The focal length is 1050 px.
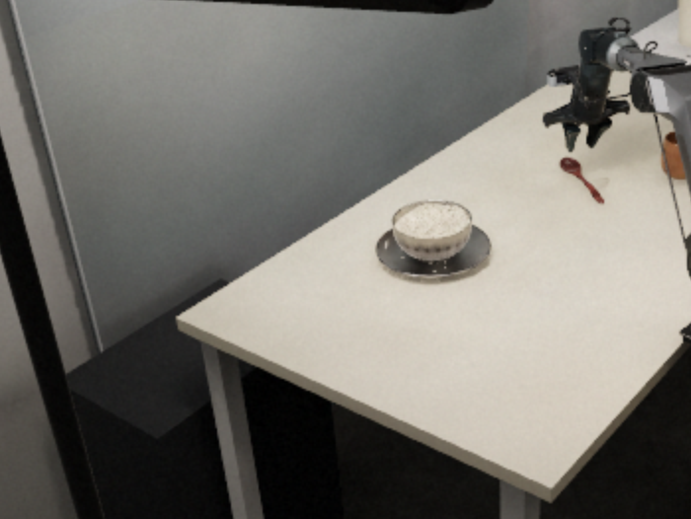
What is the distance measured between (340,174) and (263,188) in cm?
23.4

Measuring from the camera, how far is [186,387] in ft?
6.21

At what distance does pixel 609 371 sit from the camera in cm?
149.3

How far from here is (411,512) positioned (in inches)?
91.67

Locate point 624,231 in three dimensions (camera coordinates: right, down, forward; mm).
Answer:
(490, -48, 1825)

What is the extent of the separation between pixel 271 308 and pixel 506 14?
128.6cm

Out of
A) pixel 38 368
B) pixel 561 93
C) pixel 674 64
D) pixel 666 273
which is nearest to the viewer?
pixel 38 368

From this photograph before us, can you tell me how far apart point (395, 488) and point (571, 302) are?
2.974ft

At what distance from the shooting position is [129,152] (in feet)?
6.39

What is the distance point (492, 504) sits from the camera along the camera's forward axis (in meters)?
2.33

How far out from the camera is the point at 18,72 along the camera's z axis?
1.79 meters

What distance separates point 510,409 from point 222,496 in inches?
28.60

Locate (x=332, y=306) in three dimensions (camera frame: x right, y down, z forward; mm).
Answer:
(-20, 76, 1697)

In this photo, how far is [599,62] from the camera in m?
1.75

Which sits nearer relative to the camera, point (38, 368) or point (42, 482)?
point (38, 368)

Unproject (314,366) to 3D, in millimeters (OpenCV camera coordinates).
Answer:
(-45, 158, 1565)

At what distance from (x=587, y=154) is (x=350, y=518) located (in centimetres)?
94.5

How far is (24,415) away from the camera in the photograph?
6.784ft

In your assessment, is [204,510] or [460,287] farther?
[204,510]

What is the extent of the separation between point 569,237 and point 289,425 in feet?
2.16

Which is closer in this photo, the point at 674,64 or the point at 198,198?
the point at 674,64

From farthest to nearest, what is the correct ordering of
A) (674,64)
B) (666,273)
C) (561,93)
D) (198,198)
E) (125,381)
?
(561,93) > (198,198) > (125,381) > (666,273) > (674,64)

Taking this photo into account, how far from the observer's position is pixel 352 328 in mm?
1640
